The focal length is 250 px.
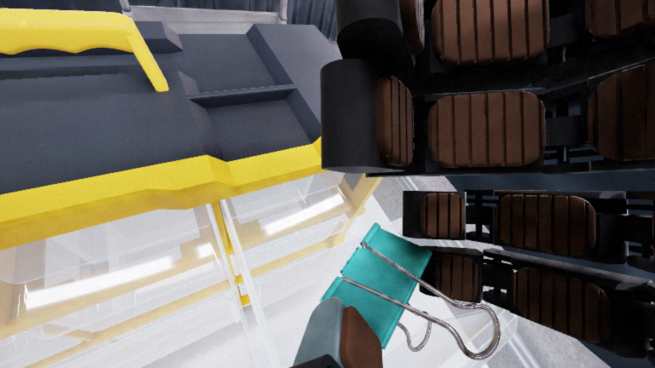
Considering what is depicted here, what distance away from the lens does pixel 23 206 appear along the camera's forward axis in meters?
0.090

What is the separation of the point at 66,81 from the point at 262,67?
11.0 centimetres

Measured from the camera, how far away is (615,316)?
0.071m

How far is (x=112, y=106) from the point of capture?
0.125 meters

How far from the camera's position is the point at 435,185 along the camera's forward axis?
4.981ft

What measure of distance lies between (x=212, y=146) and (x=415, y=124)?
10.5cm

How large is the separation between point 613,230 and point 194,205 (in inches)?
6.03

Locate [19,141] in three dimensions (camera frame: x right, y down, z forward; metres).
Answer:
(-0.128, -0.018, 0.104)

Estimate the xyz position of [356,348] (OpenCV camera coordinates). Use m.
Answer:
(0.008, 0.044, 0.067)

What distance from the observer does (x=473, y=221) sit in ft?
0.335

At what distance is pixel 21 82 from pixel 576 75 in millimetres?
222

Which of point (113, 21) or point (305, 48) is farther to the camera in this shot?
point (305, 48)

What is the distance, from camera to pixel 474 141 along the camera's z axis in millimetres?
60

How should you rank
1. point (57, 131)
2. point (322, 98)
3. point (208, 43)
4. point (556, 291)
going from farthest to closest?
point (208, 43)
point (57, 131)
point (556, 291)
point (322, 98)

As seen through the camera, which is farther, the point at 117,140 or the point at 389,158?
the point at 117,140

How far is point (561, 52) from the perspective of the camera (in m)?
0.064

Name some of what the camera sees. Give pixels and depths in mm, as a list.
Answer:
- green binder clip (381, 303): 93 mm

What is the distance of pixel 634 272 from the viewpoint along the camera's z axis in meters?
0.927
